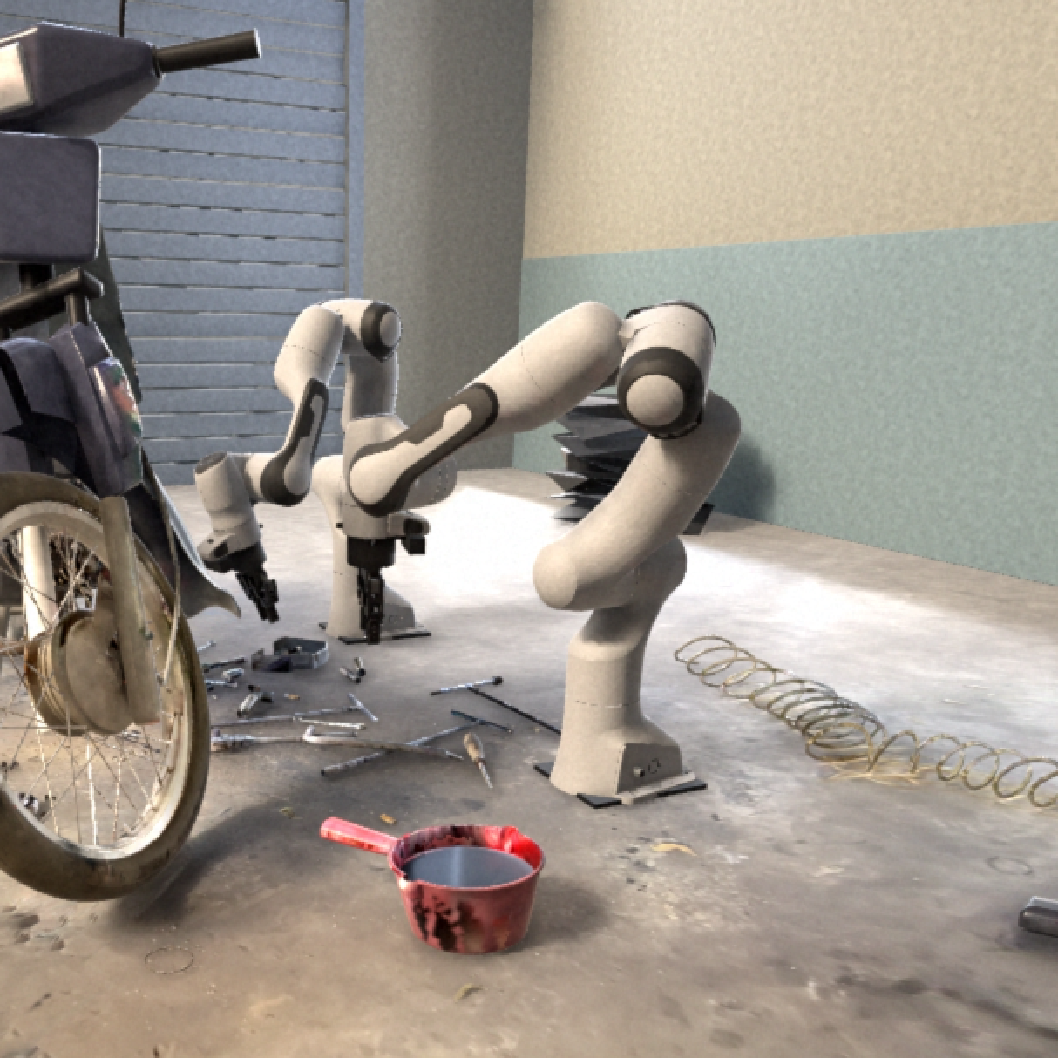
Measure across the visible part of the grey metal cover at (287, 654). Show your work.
Physical size ≈ 15.4 cm
Edges: (252, 654), (328, 654)
Size in the image = 328 − 252 = 76 px
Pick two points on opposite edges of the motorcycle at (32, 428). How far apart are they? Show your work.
Physical size ≈ 102.7 cm
Edges: (22, 883), (41, 22)
Size in the image = √((41 − 22)² + (883 − 22)²) = 861 px
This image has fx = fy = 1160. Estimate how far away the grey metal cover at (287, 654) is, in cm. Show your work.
Distance = focal length × physical size / size in the image = 1160 × 15.4 / 76 = 235.1 cm
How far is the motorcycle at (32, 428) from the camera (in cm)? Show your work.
Distance = focal length × physical size / size in the image = 1160 × 102.7 / 861 = 138.4 cm
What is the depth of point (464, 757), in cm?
187.7
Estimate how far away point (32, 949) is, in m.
1.293
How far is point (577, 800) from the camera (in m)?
1.712
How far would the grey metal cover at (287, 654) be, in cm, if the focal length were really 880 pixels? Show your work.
Distance = focal length × physical size / size in the image = 880 × 15.4 / 76 = 178.3 cm
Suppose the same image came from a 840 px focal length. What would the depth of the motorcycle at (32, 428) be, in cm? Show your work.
Distance = focal length × physical size / size in the image = 840 × 102.7 / 861 = 100.2 cm
